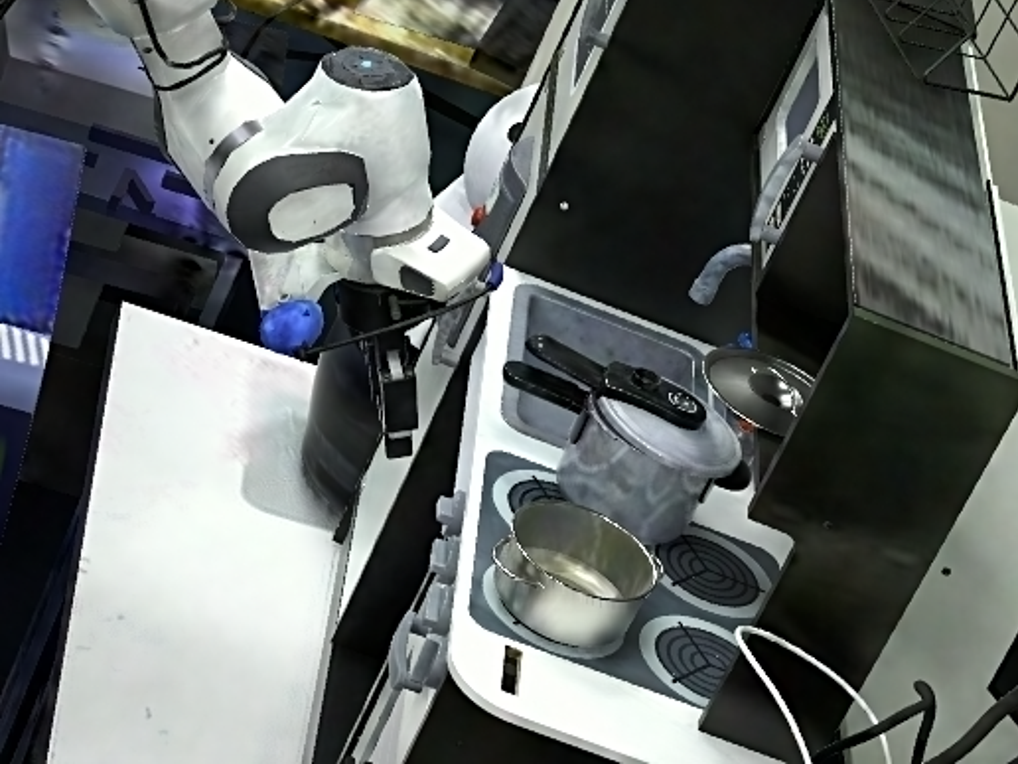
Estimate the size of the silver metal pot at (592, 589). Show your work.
Real span ≈ 11.4 cm
Edge pixels: (510, 533), (635, 616)
Span in the image = √((635 - 510)² + (616 - 533)²) = 150 px
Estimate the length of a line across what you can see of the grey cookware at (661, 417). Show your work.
Real span ≈ 19.3 cm
Edge pixels: (535, 333), (735, 467)
Span in the image = √((735 - 535)² + (467 - 333)²) = 241 px
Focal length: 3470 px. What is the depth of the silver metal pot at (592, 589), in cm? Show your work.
Depth = focal length · real span / span in the image = 3470 · 11.4 / 150 = 263.7 cm
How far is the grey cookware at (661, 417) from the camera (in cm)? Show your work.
Depth = focal length · real span / span in the image = 3470 · 19.3 / 241 = 277.9 cm
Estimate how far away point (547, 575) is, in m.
2.582
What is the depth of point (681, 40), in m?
2.971
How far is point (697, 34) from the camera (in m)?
2.968
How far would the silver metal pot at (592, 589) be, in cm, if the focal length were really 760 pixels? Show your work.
Depth = focal length · real span / span in the image = 760 · 11.4 / 150 = 57.8 cm
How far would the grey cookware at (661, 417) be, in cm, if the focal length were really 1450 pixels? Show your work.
Depth = focal length · real span / span in the image = 1450 · 19.3 / 241 = 116.1 cm
